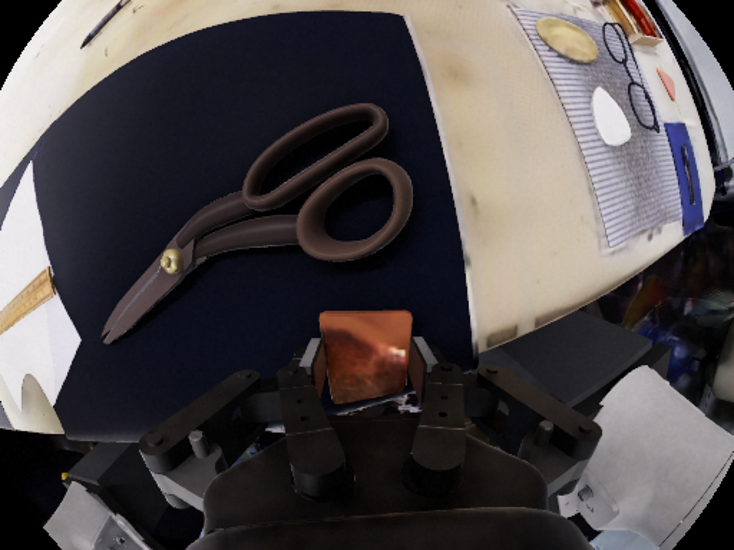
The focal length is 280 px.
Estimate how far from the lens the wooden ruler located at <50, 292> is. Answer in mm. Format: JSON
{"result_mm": 152}
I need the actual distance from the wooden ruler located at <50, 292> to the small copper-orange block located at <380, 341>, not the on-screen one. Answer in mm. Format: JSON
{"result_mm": 320}
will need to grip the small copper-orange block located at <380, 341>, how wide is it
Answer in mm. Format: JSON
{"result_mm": 45}
